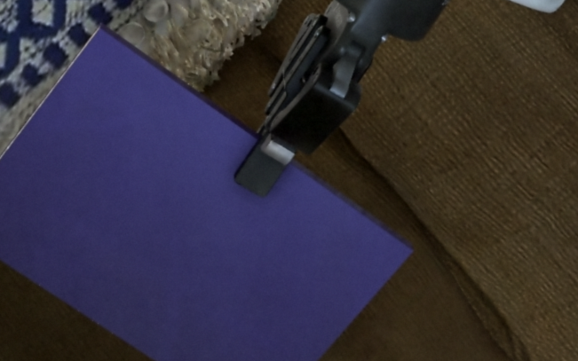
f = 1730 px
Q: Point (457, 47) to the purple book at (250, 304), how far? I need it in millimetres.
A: 332
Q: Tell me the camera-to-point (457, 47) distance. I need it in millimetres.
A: 1288
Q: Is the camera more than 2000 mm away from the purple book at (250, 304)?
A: nope
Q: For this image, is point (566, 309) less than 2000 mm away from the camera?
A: yep
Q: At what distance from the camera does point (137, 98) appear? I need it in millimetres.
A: 997
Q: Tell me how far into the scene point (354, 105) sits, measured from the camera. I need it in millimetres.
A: 939
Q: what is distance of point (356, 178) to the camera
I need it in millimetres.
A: 1252
